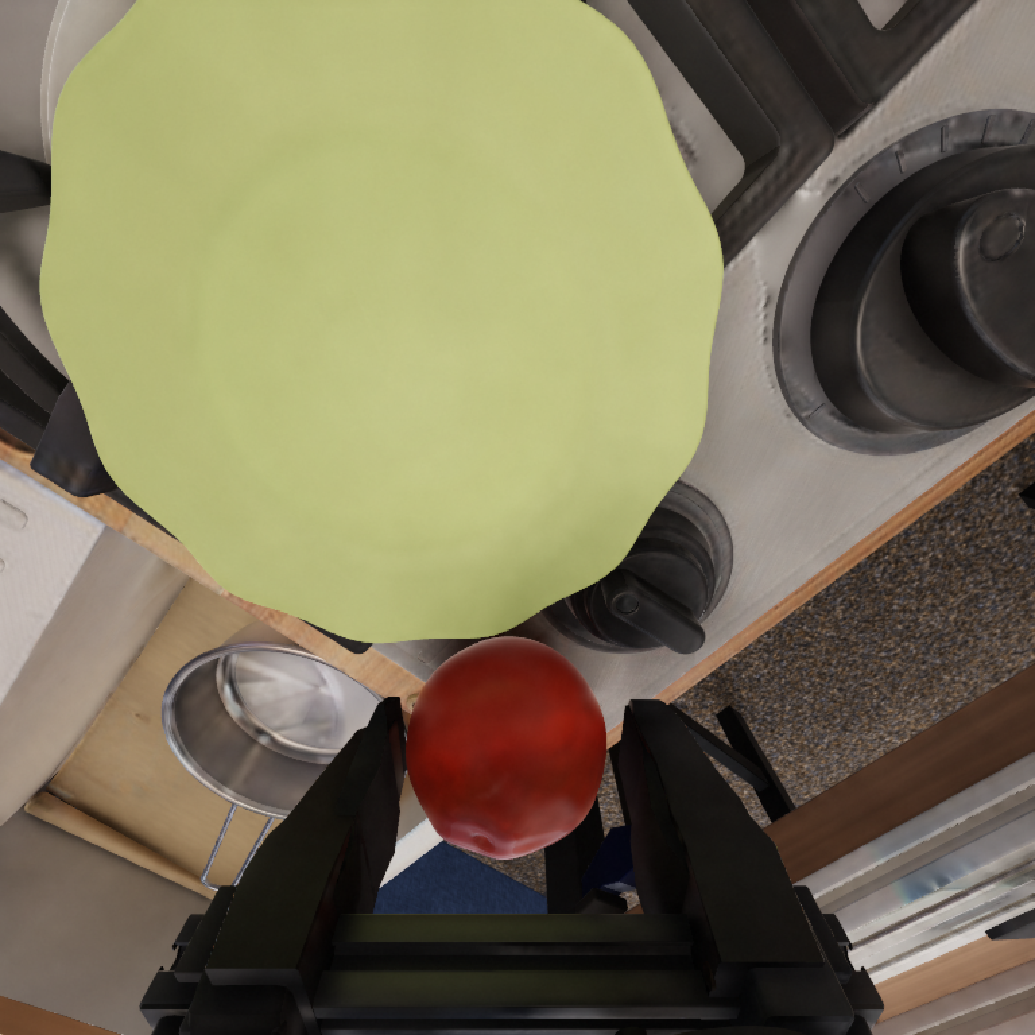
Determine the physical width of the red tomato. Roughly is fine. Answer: 4 cm
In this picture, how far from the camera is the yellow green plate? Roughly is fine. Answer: It's roughly 6 cm from the lens.
